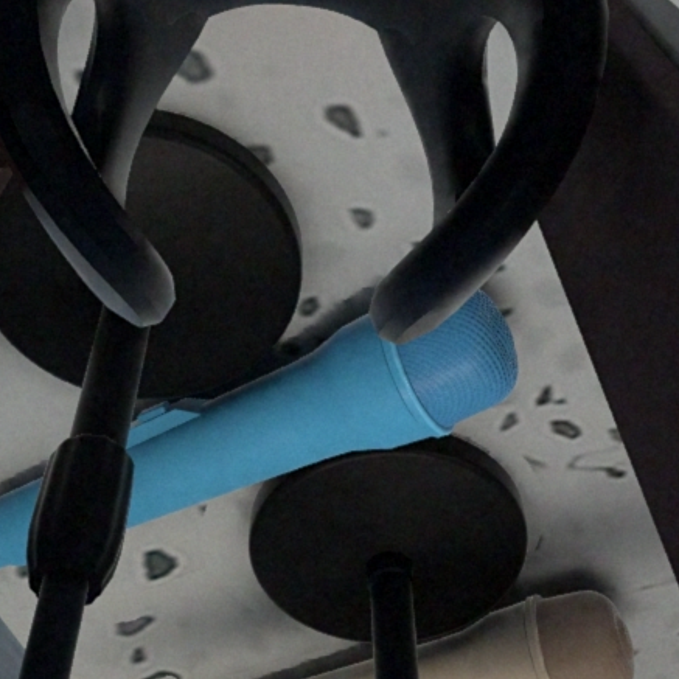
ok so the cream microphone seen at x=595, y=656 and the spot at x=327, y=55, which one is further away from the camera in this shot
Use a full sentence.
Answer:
The cream microphone seen at x=595, y=656 is the more distant one.
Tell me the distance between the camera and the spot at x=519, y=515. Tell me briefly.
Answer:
I'd estimate 48.0 cm.
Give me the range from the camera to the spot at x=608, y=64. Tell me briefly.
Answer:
That's 8.0 cm.
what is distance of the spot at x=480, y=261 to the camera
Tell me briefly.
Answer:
Close to 7.2 cm.
